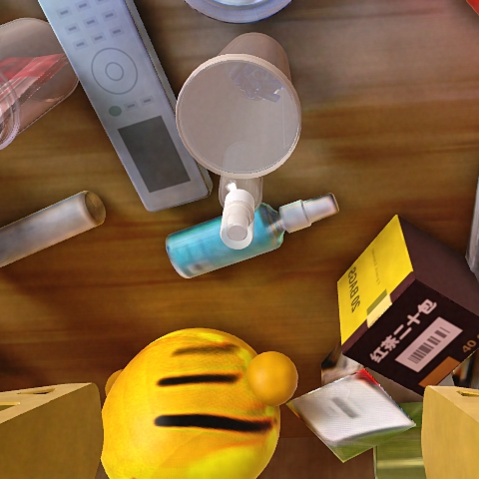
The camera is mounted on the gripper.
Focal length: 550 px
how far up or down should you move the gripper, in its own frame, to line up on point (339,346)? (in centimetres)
Down: 15.4 centimetres
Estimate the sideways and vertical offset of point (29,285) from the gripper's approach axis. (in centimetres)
Left: 22.4 centimetres, then down: 9.5 centimetres
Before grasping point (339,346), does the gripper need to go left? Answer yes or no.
No
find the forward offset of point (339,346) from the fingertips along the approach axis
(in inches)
14.1 inches
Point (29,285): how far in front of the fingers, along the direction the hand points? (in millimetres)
354 millimetres
